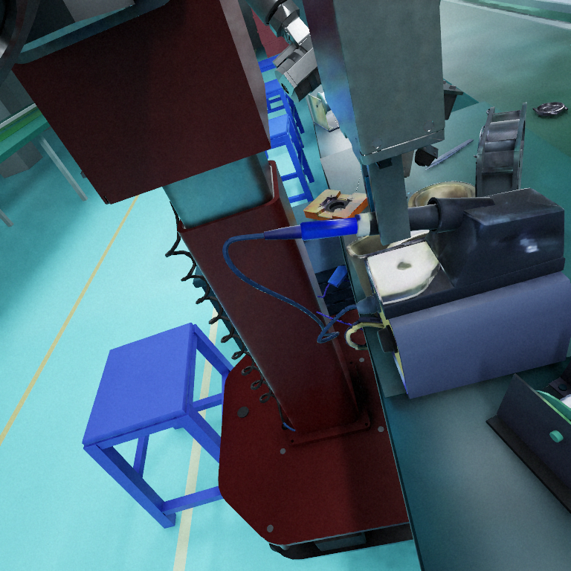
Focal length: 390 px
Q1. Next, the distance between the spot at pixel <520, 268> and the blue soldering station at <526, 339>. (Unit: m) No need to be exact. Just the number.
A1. 0.07

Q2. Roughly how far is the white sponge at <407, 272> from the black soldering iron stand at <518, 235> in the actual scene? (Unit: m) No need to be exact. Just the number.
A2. 0.09

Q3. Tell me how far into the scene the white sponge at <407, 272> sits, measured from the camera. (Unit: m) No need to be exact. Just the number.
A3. 0.34

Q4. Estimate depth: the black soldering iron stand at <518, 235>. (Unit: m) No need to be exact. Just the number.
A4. 0.29

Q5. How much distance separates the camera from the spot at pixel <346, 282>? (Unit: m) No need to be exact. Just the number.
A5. 1.01

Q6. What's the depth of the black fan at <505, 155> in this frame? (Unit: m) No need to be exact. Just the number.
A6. 0.44

